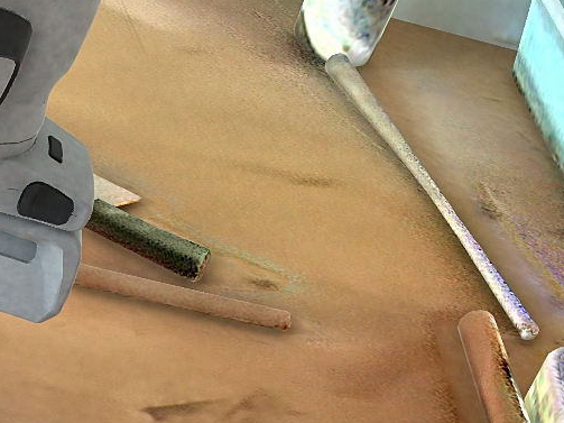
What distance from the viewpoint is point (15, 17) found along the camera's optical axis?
106.2 centimetres

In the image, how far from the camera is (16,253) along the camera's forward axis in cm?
119.9

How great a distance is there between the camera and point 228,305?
1.543 m

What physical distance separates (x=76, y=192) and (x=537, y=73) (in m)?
0.876

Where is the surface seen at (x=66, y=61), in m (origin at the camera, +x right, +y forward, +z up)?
(-0.113, 1.118, 0.079)

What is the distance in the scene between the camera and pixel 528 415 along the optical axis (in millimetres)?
1564

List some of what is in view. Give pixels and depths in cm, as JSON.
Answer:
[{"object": "cleaver", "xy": [186, 253], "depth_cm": 156.5}]

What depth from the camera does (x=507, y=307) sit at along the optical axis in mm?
1676

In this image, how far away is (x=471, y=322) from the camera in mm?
1614

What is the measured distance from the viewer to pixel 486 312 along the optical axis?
1623mm

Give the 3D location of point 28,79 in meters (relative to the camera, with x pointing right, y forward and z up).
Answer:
(-0.132, 1.107, 0.069)

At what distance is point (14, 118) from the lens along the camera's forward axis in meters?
1.125
